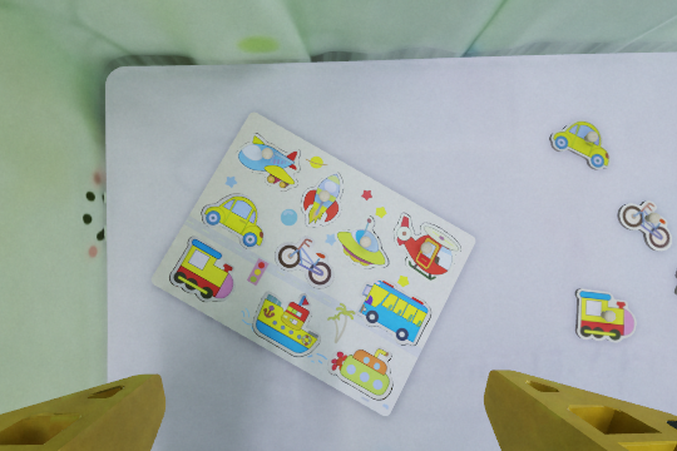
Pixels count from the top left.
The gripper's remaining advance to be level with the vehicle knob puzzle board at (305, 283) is 0.240 m.
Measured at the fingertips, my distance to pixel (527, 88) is 0.436 m.
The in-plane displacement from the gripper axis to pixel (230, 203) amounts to 0.103 m to the left and 0.025 m down.
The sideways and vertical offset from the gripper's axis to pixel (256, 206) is 0.074 m to the left and 0.028 m down.
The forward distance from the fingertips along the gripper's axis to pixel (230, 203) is 0.281 m.
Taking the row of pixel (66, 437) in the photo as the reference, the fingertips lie above it.
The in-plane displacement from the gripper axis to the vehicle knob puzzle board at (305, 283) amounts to 0.019 m to the left and 0.106 m down.
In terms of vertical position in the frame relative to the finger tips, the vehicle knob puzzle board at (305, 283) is further up.
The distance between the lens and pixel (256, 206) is 0.361 m.
